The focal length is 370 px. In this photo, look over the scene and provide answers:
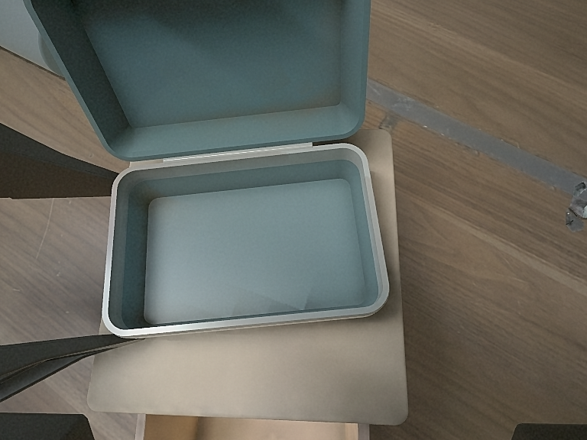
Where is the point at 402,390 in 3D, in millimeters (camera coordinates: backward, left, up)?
(-166, -49, -77)

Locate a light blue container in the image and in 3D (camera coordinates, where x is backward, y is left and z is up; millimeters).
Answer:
[243,247], at (-188, 26, -14)

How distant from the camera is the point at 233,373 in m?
0.172

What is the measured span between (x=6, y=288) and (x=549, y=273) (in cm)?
44.0

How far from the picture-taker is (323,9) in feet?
0.486

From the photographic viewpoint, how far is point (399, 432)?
259mm

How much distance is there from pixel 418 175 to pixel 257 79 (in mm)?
197

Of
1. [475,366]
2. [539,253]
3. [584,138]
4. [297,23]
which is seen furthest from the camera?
[584,138]

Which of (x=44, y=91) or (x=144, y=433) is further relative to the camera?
(x=44, y=91)

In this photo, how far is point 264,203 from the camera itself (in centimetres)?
19.5

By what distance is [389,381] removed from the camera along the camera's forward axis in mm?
168

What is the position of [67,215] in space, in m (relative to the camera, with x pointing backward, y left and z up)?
(-0.326, 0.200, 0.004)

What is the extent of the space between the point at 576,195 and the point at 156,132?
326mm

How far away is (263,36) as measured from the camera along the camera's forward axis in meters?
0.155

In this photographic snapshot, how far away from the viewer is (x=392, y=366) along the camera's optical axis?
169mm

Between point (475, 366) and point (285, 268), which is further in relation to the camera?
point (475, 366)

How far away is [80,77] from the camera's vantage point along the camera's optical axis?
5.92 inches

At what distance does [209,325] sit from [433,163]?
0.818ft
